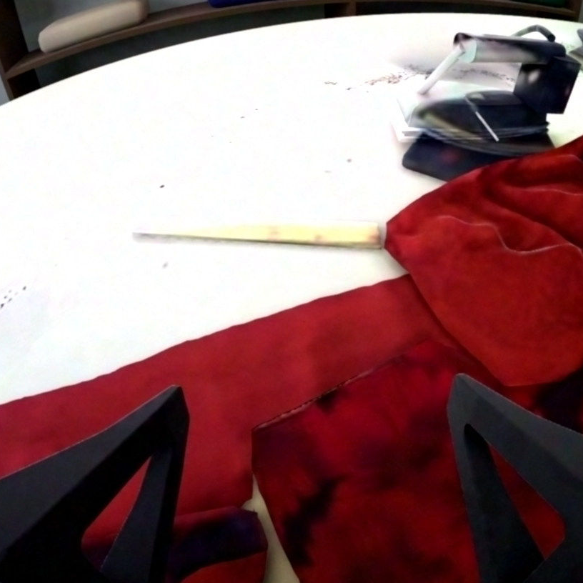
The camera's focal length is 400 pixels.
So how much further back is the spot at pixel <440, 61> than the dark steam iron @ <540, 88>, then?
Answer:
Around 31.4 cm
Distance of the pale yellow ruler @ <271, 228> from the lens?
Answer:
Around 40.0 cm
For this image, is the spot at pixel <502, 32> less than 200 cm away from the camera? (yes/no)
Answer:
Yes
